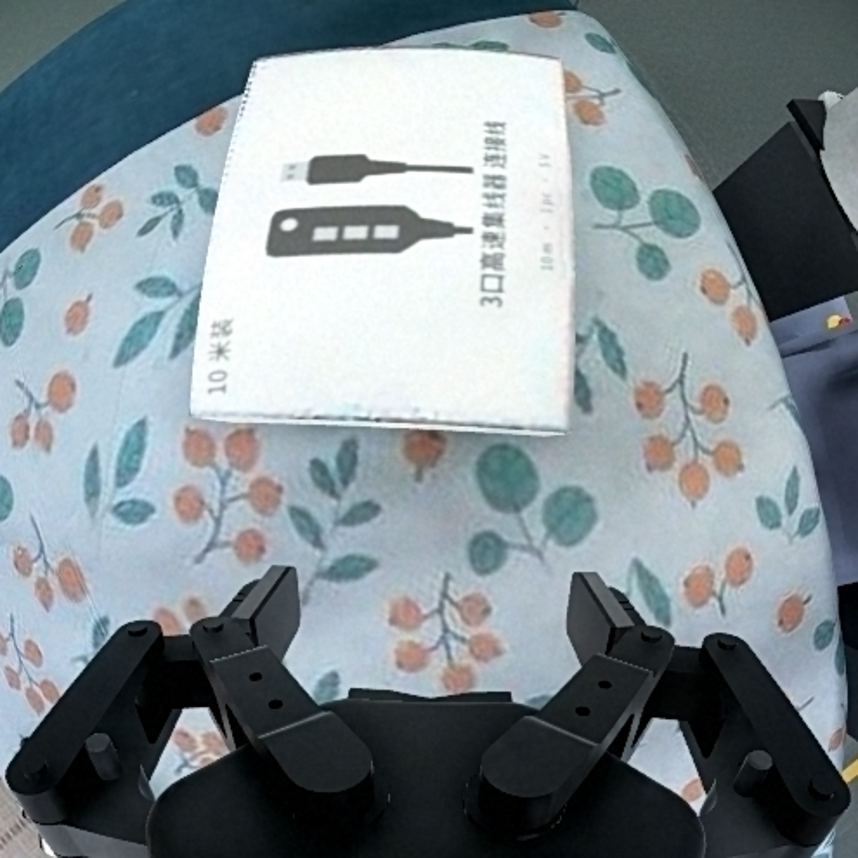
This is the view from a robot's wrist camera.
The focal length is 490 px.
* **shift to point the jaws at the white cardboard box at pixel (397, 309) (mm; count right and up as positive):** (-16, 94)
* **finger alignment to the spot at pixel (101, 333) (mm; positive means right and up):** (-206, 102)
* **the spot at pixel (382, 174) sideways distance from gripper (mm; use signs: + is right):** -24
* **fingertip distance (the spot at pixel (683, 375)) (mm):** 188
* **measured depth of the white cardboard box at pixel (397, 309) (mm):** 192
